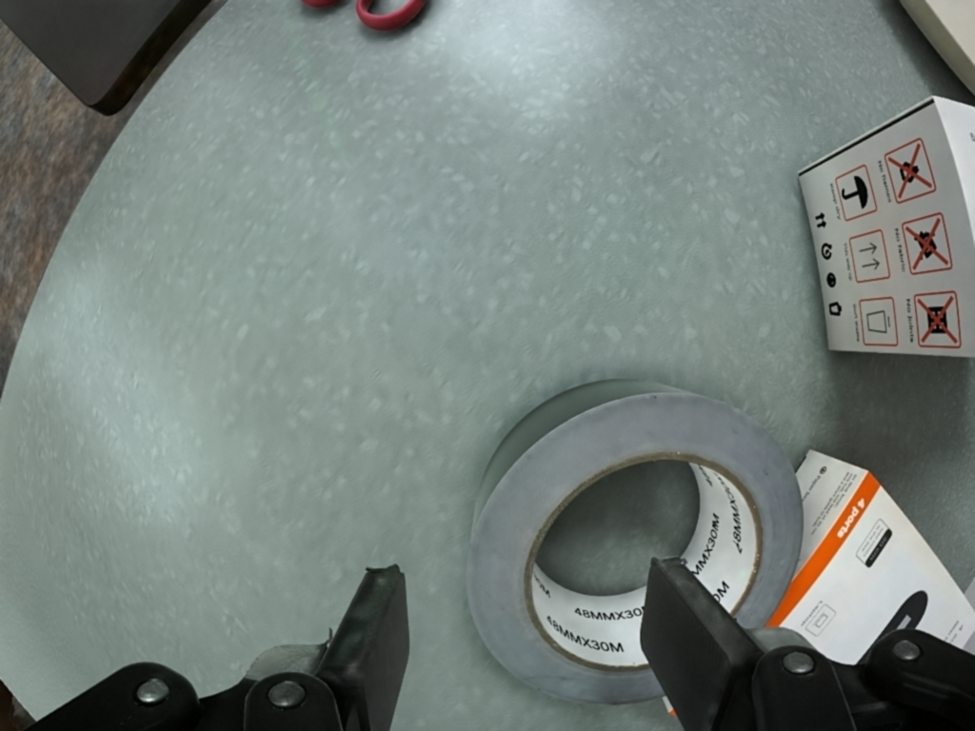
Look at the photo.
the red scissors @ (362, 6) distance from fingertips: 23.5 centimetres
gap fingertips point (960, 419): 28.5 centimetres
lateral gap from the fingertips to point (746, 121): 10.9 centimetres right
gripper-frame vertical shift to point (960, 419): 1.7 centimetres up
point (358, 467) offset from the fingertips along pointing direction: 8.9 centimetres
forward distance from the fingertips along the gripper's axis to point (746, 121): 8.4 centimetres
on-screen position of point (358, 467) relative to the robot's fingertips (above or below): above
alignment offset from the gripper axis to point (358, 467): 6.1 centimetres left, 0.7 centimetres up
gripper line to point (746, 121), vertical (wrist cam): 16.0 centimetres up
